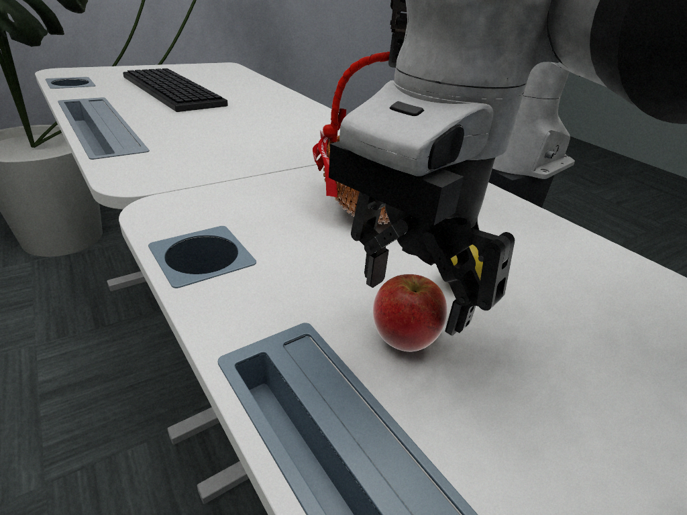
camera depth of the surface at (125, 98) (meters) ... 1.024
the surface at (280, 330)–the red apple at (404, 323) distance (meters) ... 0.128
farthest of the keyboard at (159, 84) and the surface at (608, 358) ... keyboard at (159, 84)
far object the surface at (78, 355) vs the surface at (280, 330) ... surface at (78, 355)
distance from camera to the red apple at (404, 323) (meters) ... 0.373
